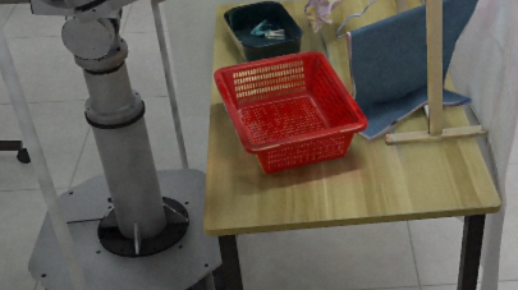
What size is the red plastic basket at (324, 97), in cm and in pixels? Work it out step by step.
True size: about 26.7 cm
Edge pixels: (232, 123), (351, 96)
Apparent size = sqrt((351 - 232)^2 + (123 - 96)^2) = 122 px
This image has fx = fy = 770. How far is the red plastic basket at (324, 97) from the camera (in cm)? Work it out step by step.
Depth = focal length * true size / apparent size = 770 * 26.7 / 122 = 168.5 cm
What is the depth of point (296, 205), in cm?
156.8
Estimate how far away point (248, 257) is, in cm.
251.8
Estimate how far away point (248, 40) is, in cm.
210.7
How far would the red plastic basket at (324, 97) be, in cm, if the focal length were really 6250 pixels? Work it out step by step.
Depth = focal length * true size / apparent size = 6250 * 26.7 / 122 = 1367.8 cm
